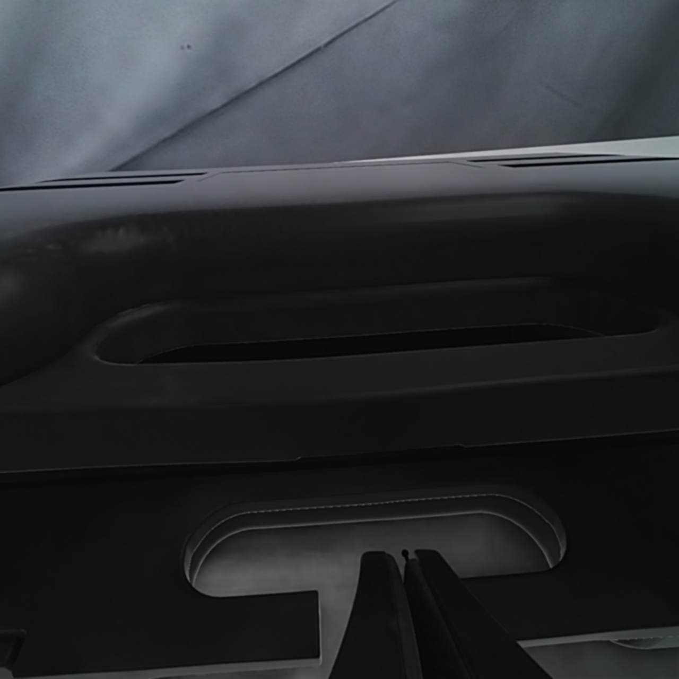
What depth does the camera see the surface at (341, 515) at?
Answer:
about 12.9 cm
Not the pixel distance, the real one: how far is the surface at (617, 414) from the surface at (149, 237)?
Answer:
about 8.3 cm
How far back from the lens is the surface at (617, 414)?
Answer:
about 5.9 cm
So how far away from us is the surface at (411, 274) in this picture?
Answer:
about 9.0 cm
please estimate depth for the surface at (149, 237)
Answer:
about 8.3 cm
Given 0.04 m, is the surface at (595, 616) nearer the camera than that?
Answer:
no
